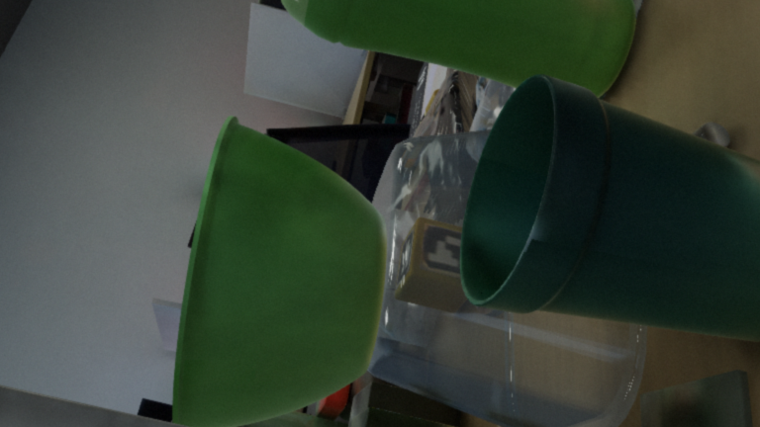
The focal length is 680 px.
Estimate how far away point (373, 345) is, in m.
0.29
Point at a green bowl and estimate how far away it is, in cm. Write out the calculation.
Position in the image: (296, 339)
Endpoints: (262, 421), (306, 155)
Size in the image = √((306 − 262)² + (421 − 155)²) = 270 px
Actual size ≈ 11.2 cm
Distance = focal length × actual size / size in the image = 680 × 11.2 / 270 = 28.2 cm
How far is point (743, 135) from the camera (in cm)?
24.2
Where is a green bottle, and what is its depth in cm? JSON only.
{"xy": [434, 0], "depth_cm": 34.2}
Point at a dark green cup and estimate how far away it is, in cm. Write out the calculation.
Position in the image: (688, 230)
Endpoints: (622, 322), (683, 131)
Size in the image = √((683 − 622)² + (322 − 131)²) = 201 px
Actual size ≈ 5.8 cm
Distance = focal length × actual size / size in the image = 680 × 5.8 / 201 = 19.6 cm
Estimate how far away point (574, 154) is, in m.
0.18
